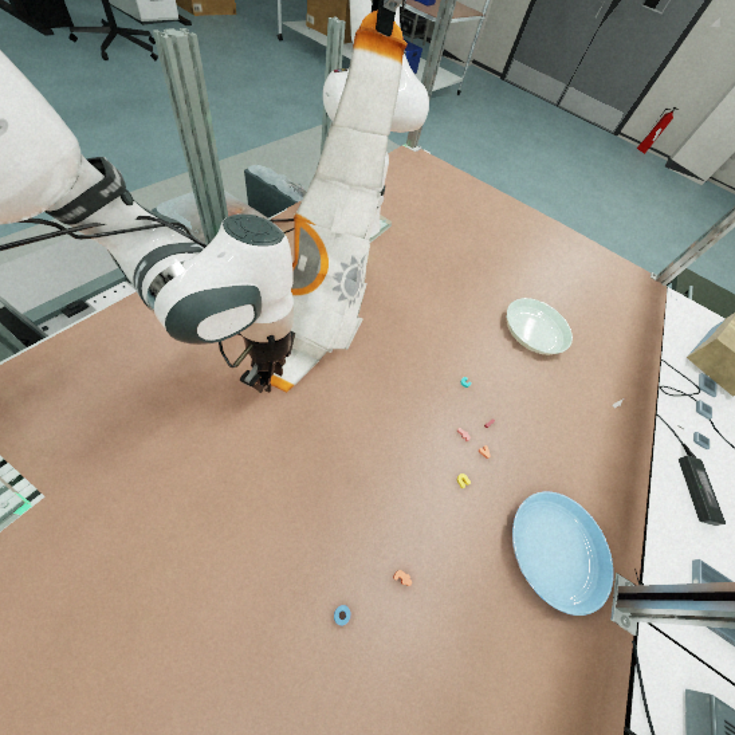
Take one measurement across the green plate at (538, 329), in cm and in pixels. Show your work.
Real span ≈ 19.5 cm
Edge pixels: (513, 301), (562, 351)
Span in pixels = sqrt((562 - 513)^2 + (351 - 301)^2) = 70 px
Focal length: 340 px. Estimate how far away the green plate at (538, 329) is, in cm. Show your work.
Distance from the camera = focal length * real span / span in pixels = 340 * 19.5 / 70 = 94.7 cm
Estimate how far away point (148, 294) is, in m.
0.395
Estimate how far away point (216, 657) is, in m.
0.475
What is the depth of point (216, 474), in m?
0.603
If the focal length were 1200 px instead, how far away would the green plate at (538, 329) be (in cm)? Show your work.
Distance from the camera = focal length * real span / span in pixels = 1200 * 19.5 / 70 = 334.3 cm
